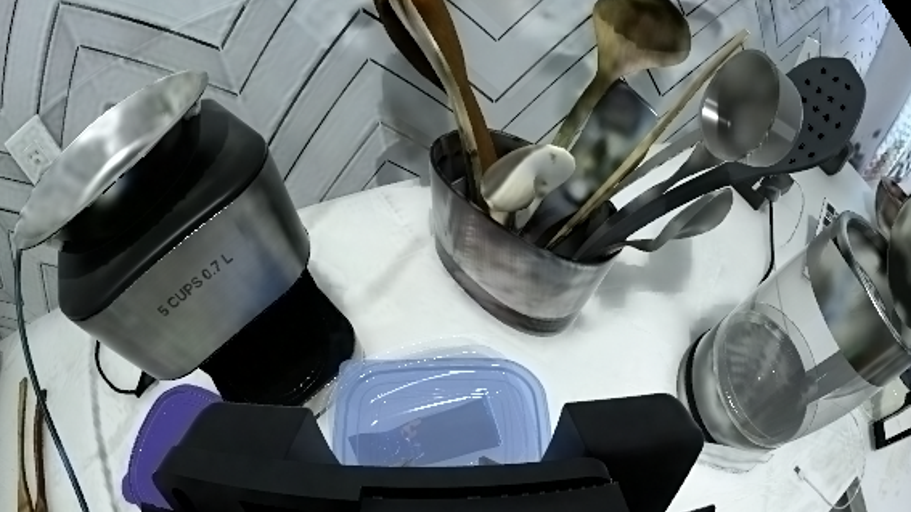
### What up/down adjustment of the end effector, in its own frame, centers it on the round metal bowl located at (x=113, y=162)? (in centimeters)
The gripper should go 14.2 centimeters up.

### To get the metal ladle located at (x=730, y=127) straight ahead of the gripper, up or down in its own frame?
It's up in the gripper's frame.

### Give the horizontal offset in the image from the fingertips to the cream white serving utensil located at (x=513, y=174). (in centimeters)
Something like 4.9 centimeters right.

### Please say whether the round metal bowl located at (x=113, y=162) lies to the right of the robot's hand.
No

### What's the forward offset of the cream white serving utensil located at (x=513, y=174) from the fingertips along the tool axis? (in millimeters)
Still 163 millimeters.

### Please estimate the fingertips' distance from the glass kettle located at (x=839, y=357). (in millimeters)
I'd put it at 262 millimeters.

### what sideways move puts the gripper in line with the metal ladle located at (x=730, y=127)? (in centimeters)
I'd say 17.0 centimeters right.

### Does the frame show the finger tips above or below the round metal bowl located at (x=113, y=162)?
In the frame, the finger tips are below the round metal bowl located at (x=113, y=162).

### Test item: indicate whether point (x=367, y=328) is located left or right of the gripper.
From what I can see, left.

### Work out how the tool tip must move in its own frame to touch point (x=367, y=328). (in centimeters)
The gripper should go 8.0 centimeters left, 6.0 centimeters down and 23.0 centimeters forward.

